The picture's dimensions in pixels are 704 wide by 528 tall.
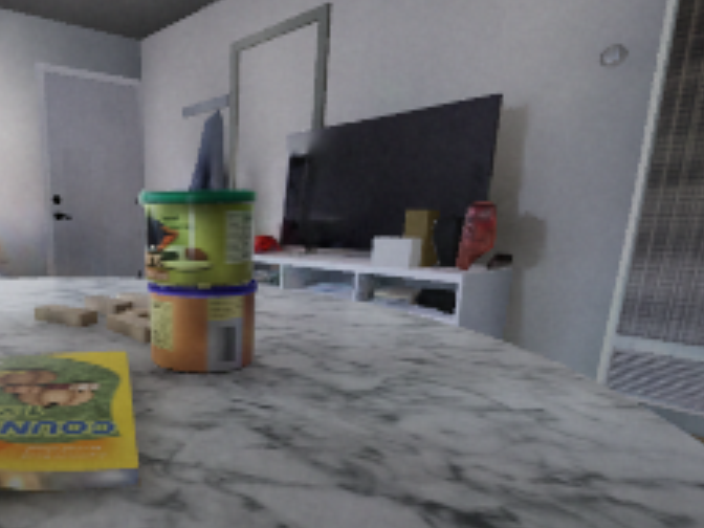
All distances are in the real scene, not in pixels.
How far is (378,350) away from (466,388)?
0.10 metres

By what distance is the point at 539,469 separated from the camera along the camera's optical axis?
0.26 m

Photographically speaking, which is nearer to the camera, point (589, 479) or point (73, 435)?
point (73, 435)

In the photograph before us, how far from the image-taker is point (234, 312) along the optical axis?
344mm

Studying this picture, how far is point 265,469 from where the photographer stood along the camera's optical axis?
0.21m

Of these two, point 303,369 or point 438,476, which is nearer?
point 438,476

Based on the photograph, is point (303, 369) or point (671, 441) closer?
point (671, 441)

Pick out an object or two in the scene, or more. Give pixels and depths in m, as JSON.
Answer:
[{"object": "book", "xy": [33, 429], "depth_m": 0.194}, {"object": "open green can", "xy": [180, 234], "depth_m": 0.323}]

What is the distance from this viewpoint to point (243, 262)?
35.1 centimetres

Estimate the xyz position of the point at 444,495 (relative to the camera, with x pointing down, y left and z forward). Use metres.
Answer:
(0.101, -0.033, 0.221)

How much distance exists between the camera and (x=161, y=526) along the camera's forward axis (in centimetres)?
15.9

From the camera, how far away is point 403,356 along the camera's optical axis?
0.44 m

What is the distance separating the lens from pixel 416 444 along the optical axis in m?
0.27

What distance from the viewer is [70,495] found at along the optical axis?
0.17m

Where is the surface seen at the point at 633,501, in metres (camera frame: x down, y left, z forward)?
(0.103, -0.104, 0.243)

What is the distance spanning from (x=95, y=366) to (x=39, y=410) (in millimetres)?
87

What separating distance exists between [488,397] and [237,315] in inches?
6.72

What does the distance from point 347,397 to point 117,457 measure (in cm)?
16.7
